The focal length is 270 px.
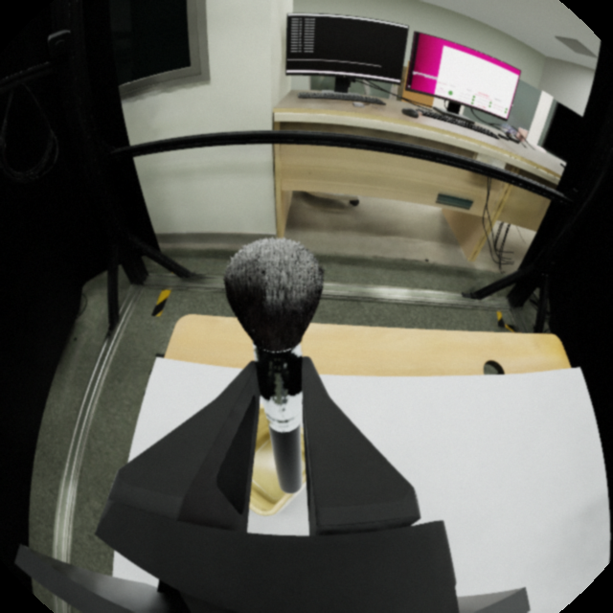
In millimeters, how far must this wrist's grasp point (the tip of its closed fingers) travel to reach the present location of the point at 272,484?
232

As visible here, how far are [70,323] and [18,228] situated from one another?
613 millimetres

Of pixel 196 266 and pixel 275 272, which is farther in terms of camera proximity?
pixel 196 266

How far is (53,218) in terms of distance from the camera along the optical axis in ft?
2.509

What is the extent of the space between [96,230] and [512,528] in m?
1.602

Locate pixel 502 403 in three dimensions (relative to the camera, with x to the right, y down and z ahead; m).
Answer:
(0.302, 0.150, 0.328)

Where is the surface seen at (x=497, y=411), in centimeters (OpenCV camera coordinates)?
(28.8, 15.8, 32.1)

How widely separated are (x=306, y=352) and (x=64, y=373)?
4.228 ft

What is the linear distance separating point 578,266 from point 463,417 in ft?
4.662

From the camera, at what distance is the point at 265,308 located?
3.27 inches

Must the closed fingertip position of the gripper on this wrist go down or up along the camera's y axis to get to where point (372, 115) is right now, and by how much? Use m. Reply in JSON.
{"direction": "up", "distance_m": 0.806}

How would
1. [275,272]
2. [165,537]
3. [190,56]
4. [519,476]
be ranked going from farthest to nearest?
[190,56]
[519,476]
[275,272]
[165,537]

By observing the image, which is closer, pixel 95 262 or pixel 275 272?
pixel 275 272

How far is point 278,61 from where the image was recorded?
84.8 centimetres

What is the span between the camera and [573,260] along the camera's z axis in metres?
0.965

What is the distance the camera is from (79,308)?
1.122m

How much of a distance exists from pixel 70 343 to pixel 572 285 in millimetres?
2652

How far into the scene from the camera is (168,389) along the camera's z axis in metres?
0.334

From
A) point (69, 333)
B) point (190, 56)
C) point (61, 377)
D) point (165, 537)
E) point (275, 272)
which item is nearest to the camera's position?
point (165, 537)

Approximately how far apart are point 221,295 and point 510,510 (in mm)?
1267

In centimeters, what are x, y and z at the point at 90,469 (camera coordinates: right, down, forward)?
(-83.4, 63.1, 68.8)

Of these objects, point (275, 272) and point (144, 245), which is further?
point (144, 245)

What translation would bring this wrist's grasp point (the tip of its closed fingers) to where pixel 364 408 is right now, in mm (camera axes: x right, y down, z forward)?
(86, 105, 216)

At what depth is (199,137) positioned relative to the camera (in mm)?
737

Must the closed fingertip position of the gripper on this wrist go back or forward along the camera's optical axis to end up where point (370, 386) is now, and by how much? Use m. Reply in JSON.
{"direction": "forward", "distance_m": 0.236}

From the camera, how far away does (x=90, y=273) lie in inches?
44.58

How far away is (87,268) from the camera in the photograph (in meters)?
1.096
